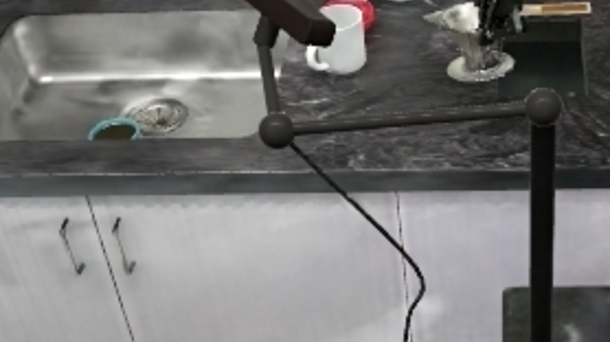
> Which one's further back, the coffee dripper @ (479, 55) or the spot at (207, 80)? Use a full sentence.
Measured from the camera, the farther of the coffee dripper @ (479, 55) and the spot at (207, 80) is the spot at (207, 80).
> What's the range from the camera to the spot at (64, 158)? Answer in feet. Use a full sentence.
The spot at (64, 158) appears at a camera distance of 5.9 feet.
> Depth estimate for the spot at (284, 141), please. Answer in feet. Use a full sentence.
Relative to the camera, the spot at (284, 141) sits at a depth of 3.9 feet.
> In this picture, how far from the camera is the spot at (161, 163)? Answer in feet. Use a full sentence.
From the lens, the spot at (161, 163) is about 5.7 feet away.
